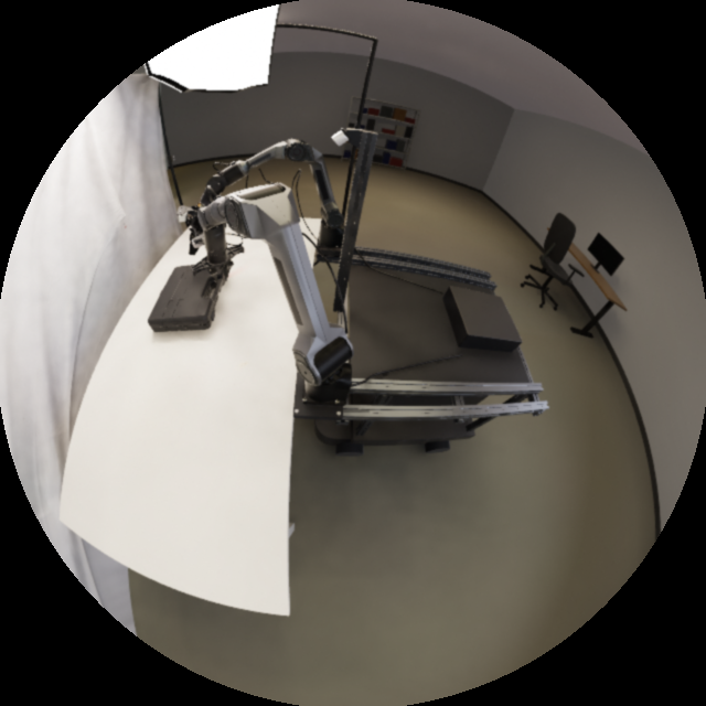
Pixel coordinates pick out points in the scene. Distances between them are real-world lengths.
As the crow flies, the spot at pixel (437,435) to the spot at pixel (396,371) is 608 millimeters.
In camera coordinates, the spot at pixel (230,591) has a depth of 277 millimeters.
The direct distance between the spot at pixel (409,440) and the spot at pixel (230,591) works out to 939 millimeters.
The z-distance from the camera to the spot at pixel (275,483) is 437 millimeters.
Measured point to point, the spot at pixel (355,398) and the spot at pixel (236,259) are 794 millimeters apart.
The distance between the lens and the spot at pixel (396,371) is 676 millimeters.
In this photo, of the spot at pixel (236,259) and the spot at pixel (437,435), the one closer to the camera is the spot at pixel (236,259).
